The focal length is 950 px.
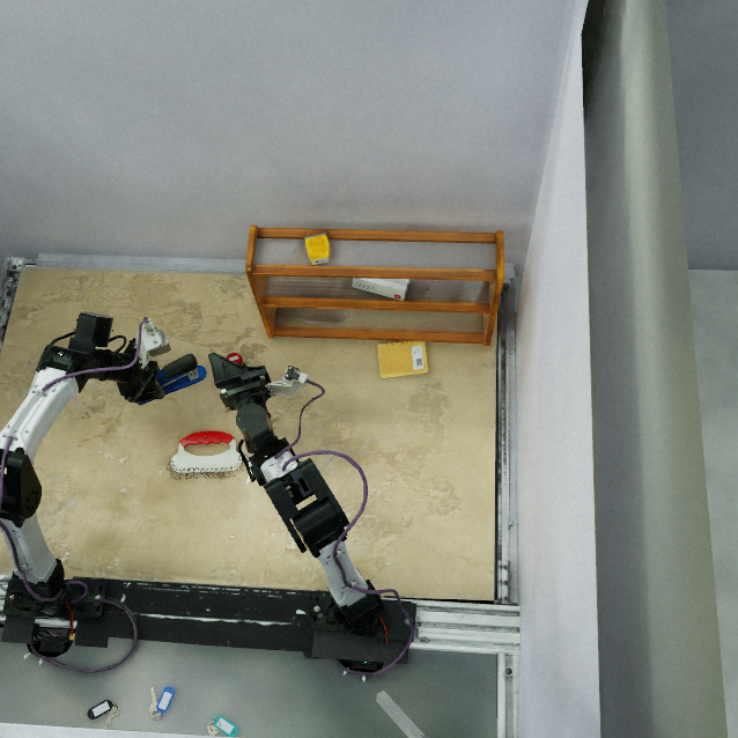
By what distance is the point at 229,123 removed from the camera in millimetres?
1723

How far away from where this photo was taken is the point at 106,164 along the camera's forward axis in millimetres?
1866

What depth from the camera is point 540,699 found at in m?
1.432

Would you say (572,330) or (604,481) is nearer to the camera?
(572,330)

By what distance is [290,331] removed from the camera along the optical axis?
2.077 meters

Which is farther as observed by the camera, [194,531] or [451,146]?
[194,531]

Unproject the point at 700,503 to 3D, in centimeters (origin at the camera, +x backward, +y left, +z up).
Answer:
(-82.2, -28.5, -11.6)

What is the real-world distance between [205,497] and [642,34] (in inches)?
49.32

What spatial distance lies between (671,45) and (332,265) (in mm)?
715

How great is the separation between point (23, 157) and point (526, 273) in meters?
1.017

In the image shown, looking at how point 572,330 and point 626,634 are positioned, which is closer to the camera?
point 626,634

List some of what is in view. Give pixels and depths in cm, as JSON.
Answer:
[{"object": "keyring holder", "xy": [183, 462], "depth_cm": 198.5}, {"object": "yellow notebook", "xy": [390, 356], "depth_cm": 205.1}, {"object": "wooden rack", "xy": [463, 287], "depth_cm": 194.4}]

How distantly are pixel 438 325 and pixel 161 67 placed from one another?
805 mm

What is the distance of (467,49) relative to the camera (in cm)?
151.5

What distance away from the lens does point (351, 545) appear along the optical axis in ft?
6.236

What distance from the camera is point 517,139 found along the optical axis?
171.9 centimetres

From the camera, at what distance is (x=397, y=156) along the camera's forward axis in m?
1.790

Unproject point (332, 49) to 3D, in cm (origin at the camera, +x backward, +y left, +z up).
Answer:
(-153.1, 5.9, 51.9)
